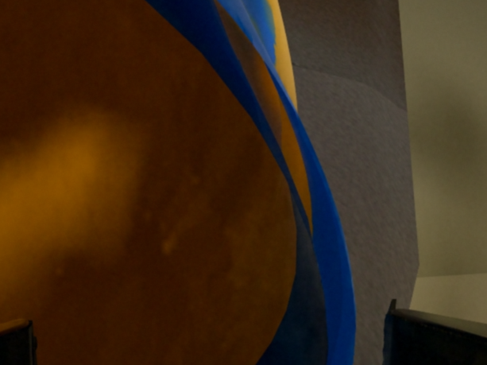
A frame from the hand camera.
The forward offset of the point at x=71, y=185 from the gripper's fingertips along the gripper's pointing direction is 179 mm.
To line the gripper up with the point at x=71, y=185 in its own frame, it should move 66 mm left and 14 mm down.
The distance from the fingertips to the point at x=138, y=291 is 134 mm.
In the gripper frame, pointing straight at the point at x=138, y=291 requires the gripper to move down.
